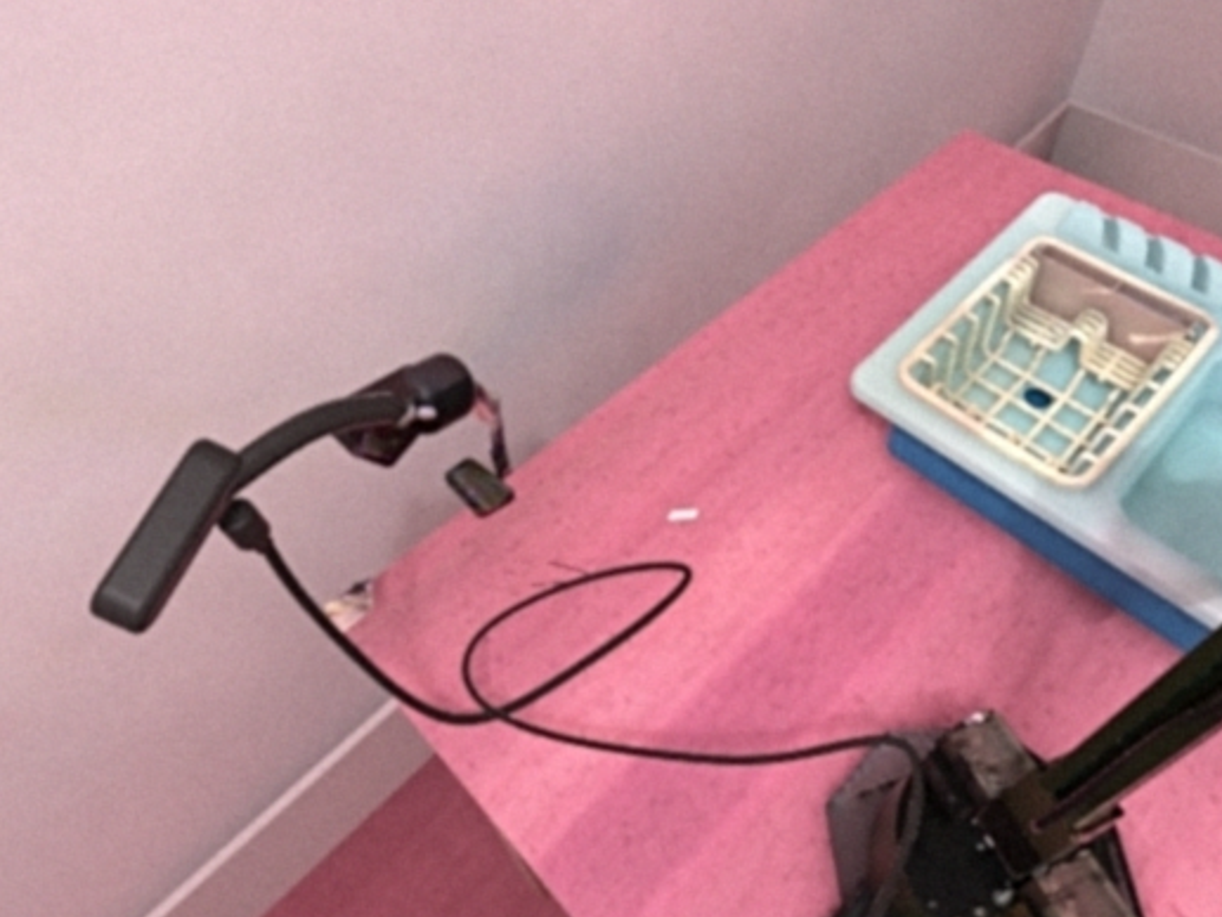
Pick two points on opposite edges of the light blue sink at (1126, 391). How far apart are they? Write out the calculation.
Actual span ≈ 25.7 cm
Opposite edges: (1024, 545), (1215, 260)
Span in pixels = √((1215 - 1024)² + (545 - 260)²) = 343 px
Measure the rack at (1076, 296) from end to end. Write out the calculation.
Actual span ≈ 14.6 cm
Opposite edges: (978, 286), (1143, 424)
Span in pixels = √((1143 - 978)² + (424 - 286)²) = 215 px
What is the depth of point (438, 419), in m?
0.479
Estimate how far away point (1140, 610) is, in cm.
58.1
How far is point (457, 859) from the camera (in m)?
1.190
